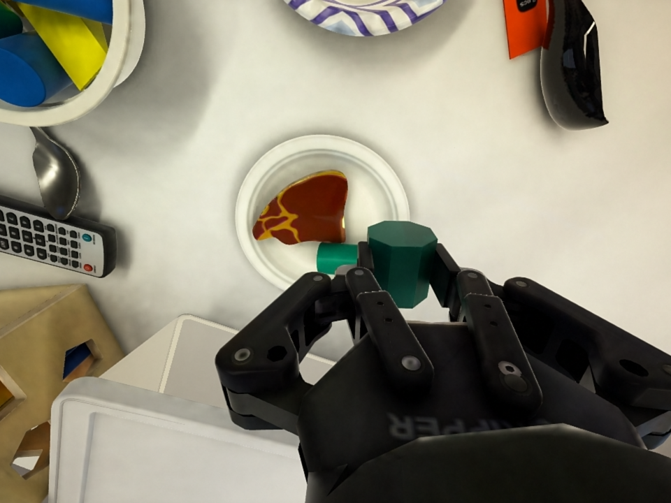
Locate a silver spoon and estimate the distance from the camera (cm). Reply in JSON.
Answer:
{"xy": [55, 165], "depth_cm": 23.3}

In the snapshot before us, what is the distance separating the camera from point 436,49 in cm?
19.7

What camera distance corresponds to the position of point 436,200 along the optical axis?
245mm

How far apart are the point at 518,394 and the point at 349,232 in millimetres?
203

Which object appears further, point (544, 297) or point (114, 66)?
point (114, 66)

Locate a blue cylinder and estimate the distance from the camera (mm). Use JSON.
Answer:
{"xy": [11, 68], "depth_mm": 150}

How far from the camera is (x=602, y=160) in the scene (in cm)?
22.9

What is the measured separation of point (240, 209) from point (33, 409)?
0.238 metres

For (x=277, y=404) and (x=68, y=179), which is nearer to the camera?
(x=277, y=404)

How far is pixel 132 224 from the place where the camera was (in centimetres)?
25.8

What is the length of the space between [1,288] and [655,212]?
25.54 inches

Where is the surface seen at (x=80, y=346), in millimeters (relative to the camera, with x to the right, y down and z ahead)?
(-266, 99, 292)

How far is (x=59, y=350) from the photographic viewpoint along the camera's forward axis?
0.841ft

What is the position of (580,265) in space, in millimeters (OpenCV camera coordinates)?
(252, 14, 273)

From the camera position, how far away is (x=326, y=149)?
0.211 m

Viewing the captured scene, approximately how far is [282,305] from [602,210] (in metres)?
0.312

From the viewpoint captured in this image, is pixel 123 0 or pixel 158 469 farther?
pixel 158 469

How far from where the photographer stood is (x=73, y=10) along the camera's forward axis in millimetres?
151

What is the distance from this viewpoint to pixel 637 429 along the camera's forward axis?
69mm
